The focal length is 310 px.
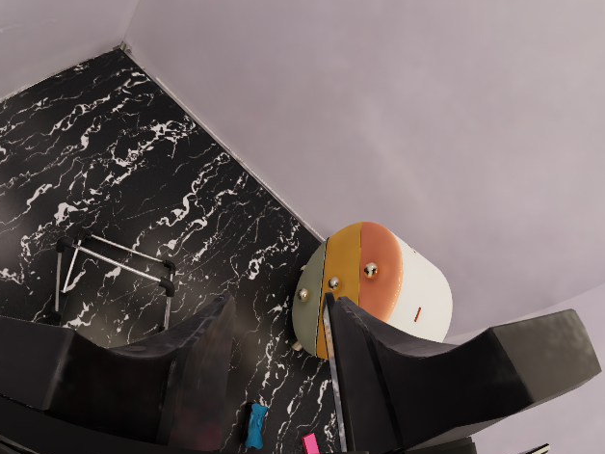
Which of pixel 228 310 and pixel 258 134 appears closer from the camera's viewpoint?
pixel 228 310

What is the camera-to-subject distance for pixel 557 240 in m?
0.518

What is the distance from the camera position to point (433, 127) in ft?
1.651

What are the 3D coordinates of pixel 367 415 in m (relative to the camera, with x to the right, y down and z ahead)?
(0.021, 0.062, 0.088)

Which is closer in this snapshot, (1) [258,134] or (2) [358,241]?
(2) [358,241]

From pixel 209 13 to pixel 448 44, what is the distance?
0.429 meters

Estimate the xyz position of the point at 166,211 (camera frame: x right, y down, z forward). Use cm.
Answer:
(-23.1, -2.6, 49.6)

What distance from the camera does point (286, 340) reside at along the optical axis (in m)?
0.551

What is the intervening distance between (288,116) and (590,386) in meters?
0.819

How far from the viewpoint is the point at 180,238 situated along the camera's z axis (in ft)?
1.626

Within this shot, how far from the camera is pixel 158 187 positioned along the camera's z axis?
502 mm

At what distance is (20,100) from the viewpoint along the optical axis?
358mm

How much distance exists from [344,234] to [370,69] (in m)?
0.291

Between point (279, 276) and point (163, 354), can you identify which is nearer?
point (163, 354)

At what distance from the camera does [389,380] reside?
0.075 metres

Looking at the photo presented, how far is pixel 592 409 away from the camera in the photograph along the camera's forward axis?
330 millimetres

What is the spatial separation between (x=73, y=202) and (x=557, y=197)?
33.66 inches
